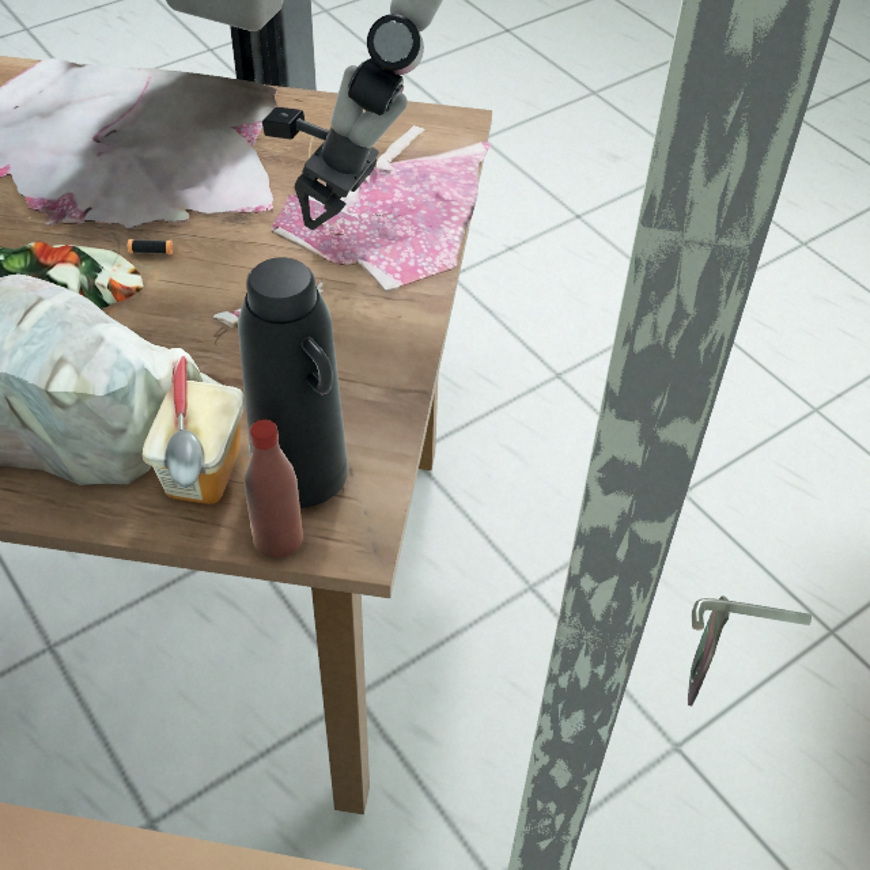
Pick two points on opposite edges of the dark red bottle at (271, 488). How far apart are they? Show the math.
Physical size ≈ 5.4 cm
Endpoints: (244, 492), (297, 486)
Apparent size = sqrt((297 - 244)^2 + (492 - 486)^2) = 53 px
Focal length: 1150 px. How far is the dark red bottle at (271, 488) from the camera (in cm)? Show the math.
Distance from the camera = focal length * physical size / apparent size = 1150 * 5.4 / 53 = 117.2 cm
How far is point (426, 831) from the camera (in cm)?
185.6
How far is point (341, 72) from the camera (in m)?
3.270
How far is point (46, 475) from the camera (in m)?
1.315
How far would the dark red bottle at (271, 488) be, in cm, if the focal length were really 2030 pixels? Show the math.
Distance from the camera = focal length * physical size / apparent size = 2030 * 5.4 / 53 = 206.8 cm
